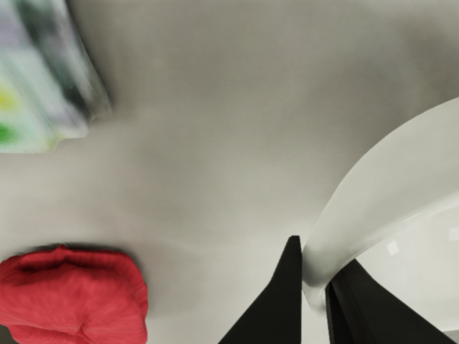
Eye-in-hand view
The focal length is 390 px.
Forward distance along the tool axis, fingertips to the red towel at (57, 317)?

31 mm.

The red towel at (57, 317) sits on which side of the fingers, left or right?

Left.

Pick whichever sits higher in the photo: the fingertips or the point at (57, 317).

The fingertips.

